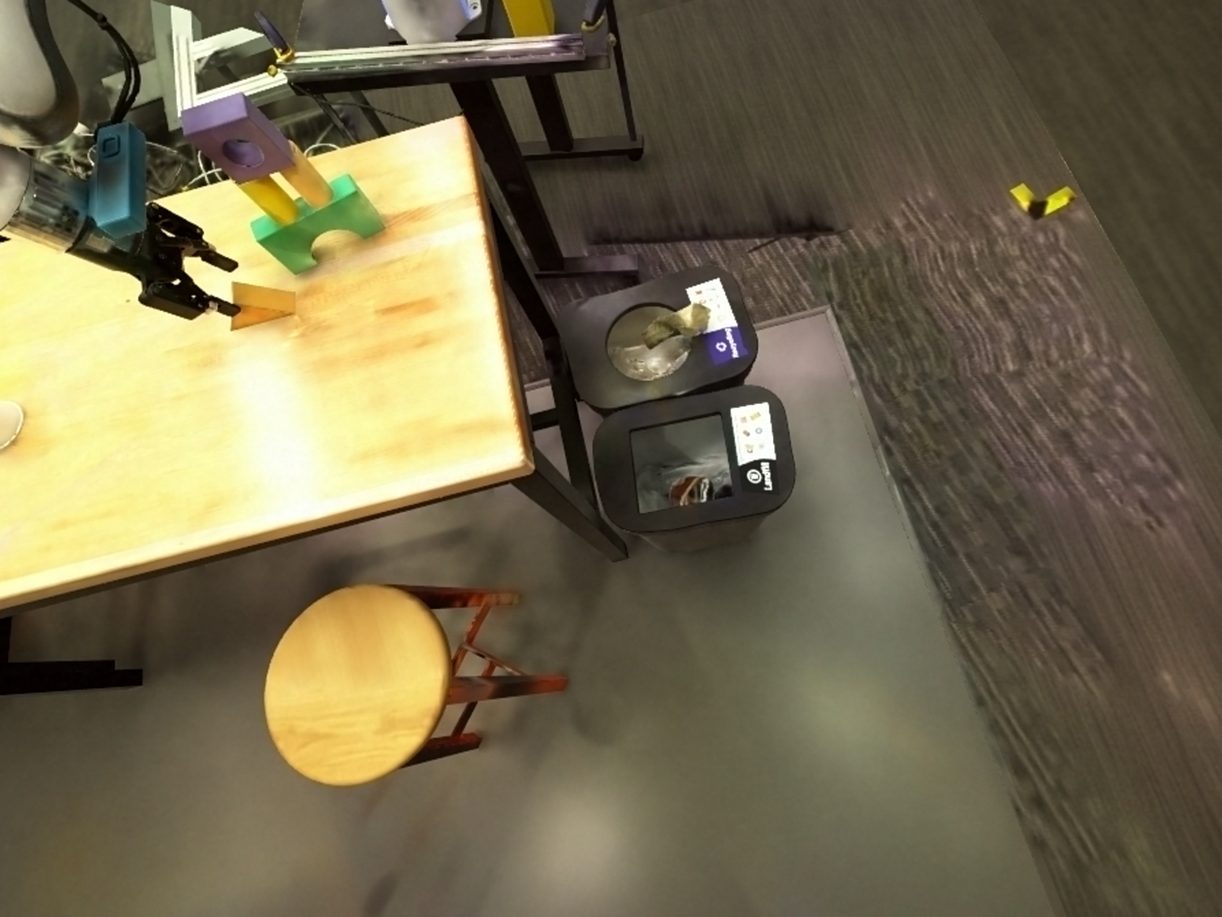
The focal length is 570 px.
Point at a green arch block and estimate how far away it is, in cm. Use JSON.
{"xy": [290, 240], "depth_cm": 79.2}
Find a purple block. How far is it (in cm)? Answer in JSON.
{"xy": [204, 130], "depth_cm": 63.1}
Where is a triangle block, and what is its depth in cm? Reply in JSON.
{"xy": [264, 307], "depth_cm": 80.0}
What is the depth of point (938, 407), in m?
1.679
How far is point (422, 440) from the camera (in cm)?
75.1
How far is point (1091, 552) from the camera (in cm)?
153.3
